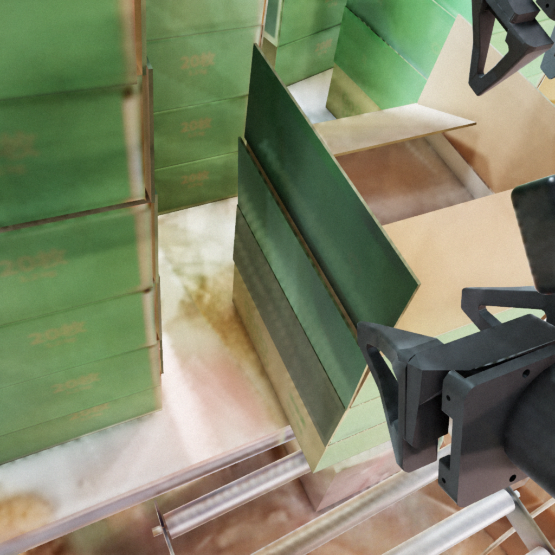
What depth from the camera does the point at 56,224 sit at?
32.6cm

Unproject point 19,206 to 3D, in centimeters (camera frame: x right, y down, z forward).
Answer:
(-14.1, -3.9, 30.9)

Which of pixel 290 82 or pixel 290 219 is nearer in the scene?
pixel 290 219

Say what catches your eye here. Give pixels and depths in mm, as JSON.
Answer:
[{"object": "green cardboard box", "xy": [330, 342], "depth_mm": 443}, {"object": "grey roller conveyor roller", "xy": [180, 517], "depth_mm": 603}]

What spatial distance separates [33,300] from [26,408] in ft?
0.522

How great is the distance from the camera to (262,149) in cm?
47.1

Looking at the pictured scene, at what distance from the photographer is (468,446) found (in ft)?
0.756

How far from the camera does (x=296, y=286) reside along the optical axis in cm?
47.8

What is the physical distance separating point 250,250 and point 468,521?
1.258 ft

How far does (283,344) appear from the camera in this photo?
562 millimetres

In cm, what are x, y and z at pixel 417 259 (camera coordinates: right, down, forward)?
(10.1, -1.3, 41.2)

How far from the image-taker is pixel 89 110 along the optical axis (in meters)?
0.279

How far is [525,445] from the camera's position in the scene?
8.94 inches

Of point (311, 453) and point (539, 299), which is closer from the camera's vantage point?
point (539, 299)

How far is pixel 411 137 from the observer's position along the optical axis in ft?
1.548

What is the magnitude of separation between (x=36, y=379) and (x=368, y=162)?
0.347 m

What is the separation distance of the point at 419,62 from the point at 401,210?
1.105 ft

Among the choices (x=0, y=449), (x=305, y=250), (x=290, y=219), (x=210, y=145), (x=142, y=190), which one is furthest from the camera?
(x=210, y=145)
